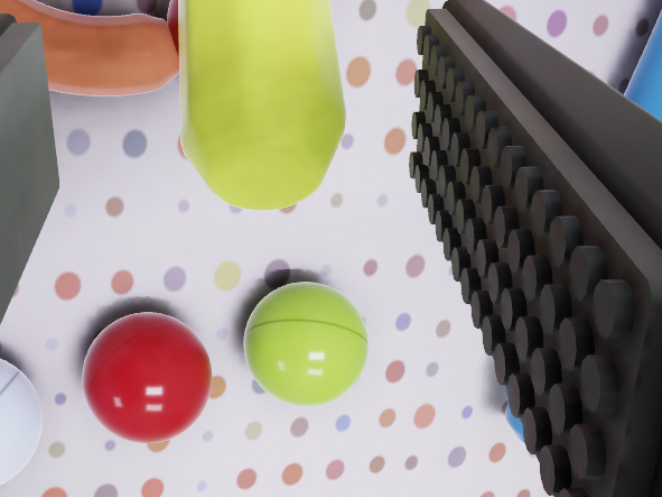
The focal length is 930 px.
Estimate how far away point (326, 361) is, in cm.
24.6
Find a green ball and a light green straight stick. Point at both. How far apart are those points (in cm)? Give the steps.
Green ball: pixel (287, 340), depth ≈ 24.7 cm
Light green straight stick: pixel (233, 130), depth ≈ 9.8 cm
Offset in the image plane ≈ 4.1 cm
Depth offset = 24.7 - 9.8 = 14.9 cm
Distance = √(offset in the image plane² + depth offset²) = √(4.1² + 14.9²) = 15.5 cm
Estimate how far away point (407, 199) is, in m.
0.28
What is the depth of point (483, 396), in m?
0.31
